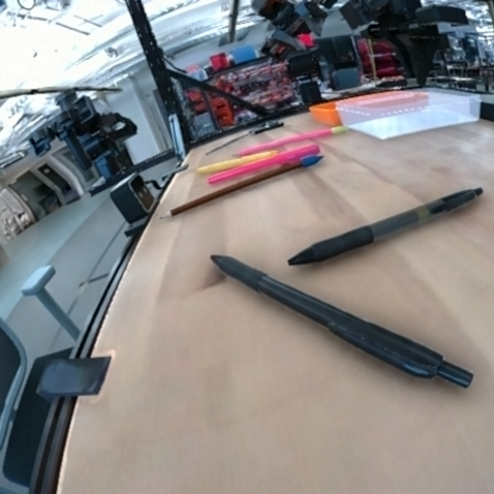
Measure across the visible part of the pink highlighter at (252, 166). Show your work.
True size ≈ 13.8 cm
Edge pixels: (207, 179), (320, 148)
Apparent size = sqrt((320 - 207)^2 + (179 - 148)^2) = 117 px
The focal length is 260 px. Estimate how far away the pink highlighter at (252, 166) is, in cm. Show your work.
Depth = focal length * true size / apparent size = 260 * 13.8 / 117 = 30.7 cm
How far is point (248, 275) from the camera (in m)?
0.131
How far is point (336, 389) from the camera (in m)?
0.080
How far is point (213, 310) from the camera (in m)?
0.133
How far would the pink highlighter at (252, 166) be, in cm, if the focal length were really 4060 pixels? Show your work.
Depth = focal length * true size / apparent size = 4060 * 13.8 / 117 = 478.9 cm
